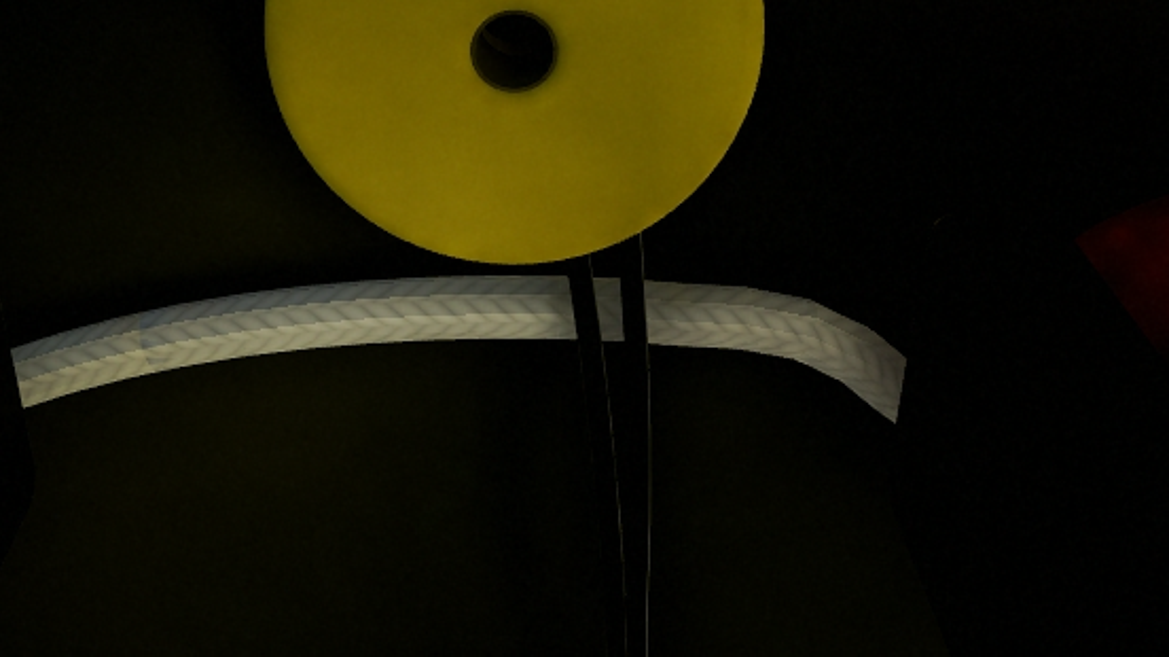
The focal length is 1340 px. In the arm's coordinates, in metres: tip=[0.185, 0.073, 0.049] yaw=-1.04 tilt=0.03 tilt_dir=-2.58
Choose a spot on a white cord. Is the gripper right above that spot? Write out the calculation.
White cord: pixel (466, 295)
Spot straight below the gripper: (464, 195)
Error right in the picture ≈ 0.000 m
Error up in the picture ≈ -0.013 m
Picture right, in the arm's axes = (cos(yaw), sin(yaw)) = (cos(-1.04), sin(-1.04)) = (0.506, -0.862)
Picture up, in the arm's axes = (-sin(yaw), cos(yaw)) = (0.862, 0.506)
Move = error right × picture right + error up × picture up = 0.000 × (0.506, -0.862) + (-0.013) × (0.862, 0.506) = (-0.011, -0.007) m
New position = tip + move = (0.185, 0.073) + (-0.011, -0.007) = (0.174, 0.066) m
Distance to move = √((-0.011)² + (-0.007)²) = 0.013 m
Lined up (within 0.02 m)? 0.013 < 0.02, so yes
